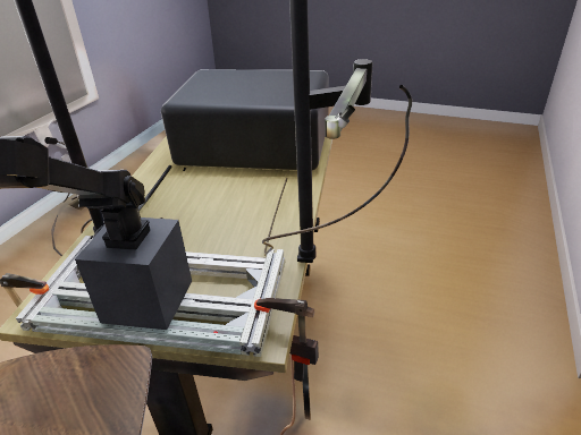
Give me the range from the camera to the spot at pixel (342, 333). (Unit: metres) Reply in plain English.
About 1.87m from the camera.

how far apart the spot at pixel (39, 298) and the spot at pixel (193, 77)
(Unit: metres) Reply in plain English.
0.90m

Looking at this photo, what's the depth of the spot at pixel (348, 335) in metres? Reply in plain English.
Around 1.86m.

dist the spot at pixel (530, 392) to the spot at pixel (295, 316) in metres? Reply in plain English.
Approximately 1.16m.

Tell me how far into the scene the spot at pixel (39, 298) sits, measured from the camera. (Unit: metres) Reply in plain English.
Estimated at 0.97m.

